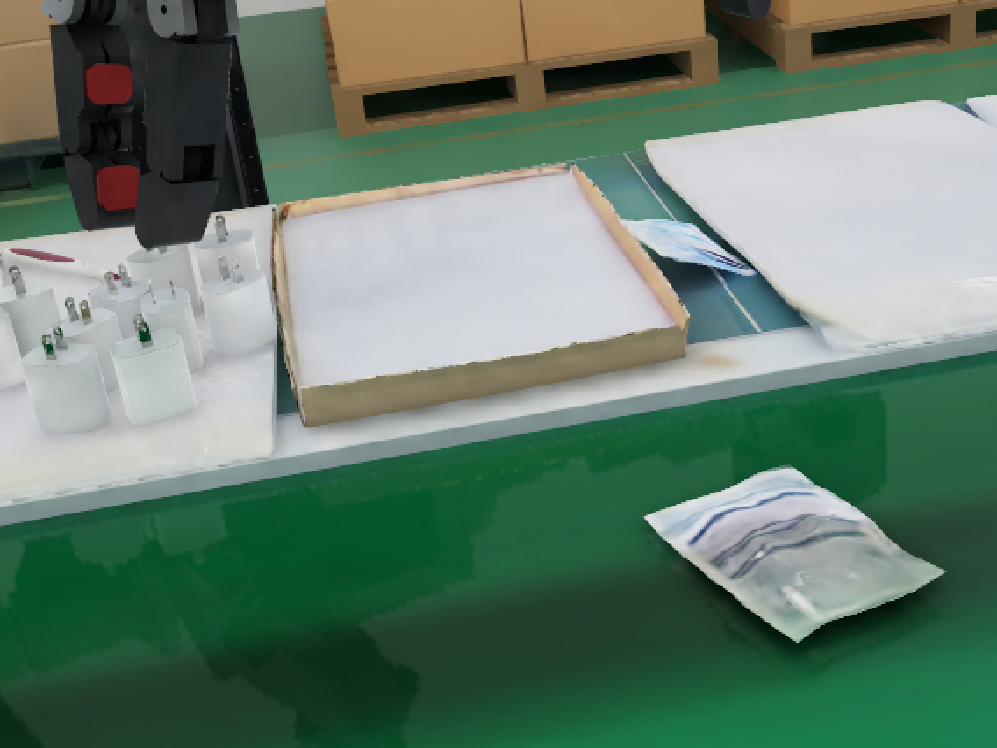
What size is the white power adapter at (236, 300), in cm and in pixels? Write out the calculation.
Physical size ≈ 5.8 cm
Opposite edges: (230, 270), (247, 354)
Size in the image = √((247 − 230)² + (354 − 270)²) = 86 px
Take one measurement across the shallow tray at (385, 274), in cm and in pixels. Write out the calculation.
Physical size ≈ 26.3 cm
Opposite edges: (277, 318), (647, 254)
Size in the image = √((647 − 277)² + (318 − 254)²) = 375 px
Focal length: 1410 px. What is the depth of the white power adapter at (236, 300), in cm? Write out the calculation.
Distance from the camera = focal length × physical size ÷ size in the image = 1410 × 5.8 ÷ 86 = 95.1 cm
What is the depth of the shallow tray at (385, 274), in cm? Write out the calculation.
Distance from the camera = focal length × physical size ÷ size in the image = 1410 × 26.3 ÷ 375 = 98.9 cm
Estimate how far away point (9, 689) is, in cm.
67.4
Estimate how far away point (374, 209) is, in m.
1.156
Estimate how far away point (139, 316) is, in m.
0.850
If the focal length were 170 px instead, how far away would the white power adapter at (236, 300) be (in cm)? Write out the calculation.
Distance from the camera = focal length × physical size ÷ size in the image = 170 × 5.8 ÷ 86 = 11.5 cm
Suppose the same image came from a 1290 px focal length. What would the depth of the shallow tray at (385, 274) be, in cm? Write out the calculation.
Distance from the camera = focal length × physical size ÷ size in the image = 1290 × 26.3 ÷ 375 = 90.5 cm
